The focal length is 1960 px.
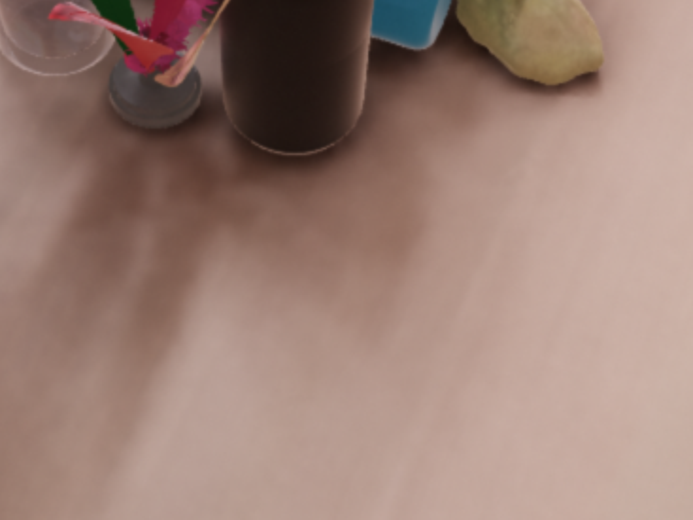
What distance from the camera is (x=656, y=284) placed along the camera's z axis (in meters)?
0.80

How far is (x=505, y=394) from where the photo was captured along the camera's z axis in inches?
30.20

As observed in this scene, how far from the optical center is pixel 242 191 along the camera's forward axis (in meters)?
0.81

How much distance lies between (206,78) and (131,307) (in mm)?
116

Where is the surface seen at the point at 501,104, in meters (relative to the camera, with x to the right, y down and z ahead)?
(0.066, -0.066, 0.842)

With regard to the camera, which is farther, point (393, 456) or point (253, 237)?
point (253, 237)

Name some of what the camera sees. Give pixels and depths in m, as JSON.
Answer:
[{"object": "colourful feather toy", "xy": [150, 86], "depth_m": 0.824}]

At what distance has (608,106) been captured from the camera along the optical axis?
84.4 centimetres

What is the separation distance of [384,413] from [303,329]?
0.05 metres

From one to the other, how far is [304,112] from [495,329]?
0.12 meters

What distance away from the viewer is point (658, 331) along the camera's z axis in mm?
785

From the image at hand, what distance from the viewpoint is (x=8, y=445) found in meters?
0.75

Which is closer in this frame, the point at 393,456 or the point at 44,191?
the point at 393,456

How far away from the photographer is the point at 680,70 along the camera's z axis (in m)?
0.86

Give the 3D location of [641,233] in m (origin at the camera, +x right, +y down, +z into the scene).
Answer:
(0.122, -0.011, 0.810)

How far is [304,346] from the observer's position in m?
0.78

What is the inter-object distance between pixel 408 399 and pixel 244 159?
0.13m
